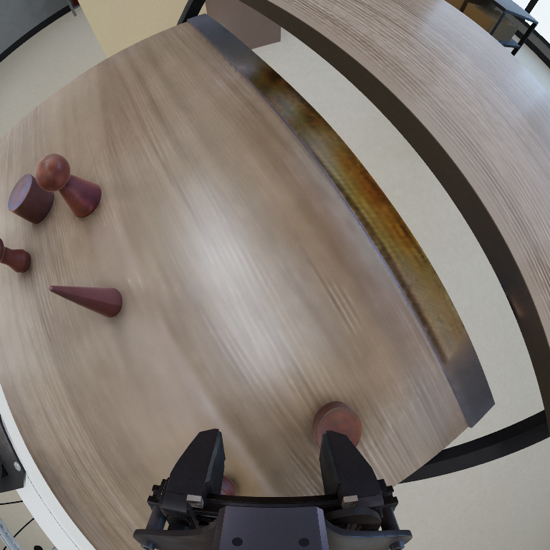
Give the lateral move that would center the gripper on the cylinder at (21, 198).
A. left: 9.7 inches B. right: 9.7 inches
A. left: 9.7 inches
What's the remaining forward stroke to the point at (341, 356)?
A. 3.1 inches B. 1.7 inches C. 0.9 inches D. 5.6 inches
A. 3.1 inches
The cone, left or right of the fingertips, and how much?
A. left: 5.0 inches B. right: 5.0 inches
A. left: 5.0 inches
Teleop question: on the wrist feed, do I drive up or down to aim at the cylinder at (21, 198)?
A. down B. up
B. up
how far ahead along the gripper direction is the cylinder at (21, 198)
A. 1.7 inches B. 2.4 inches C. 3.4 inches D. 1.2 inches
C. 3.4 inches
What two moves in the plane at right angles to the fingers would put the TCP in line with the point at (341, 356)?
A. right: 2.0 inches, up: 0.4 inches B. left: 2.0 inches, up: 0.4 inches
A. right: 2.0 inches, up: 0.4 inches
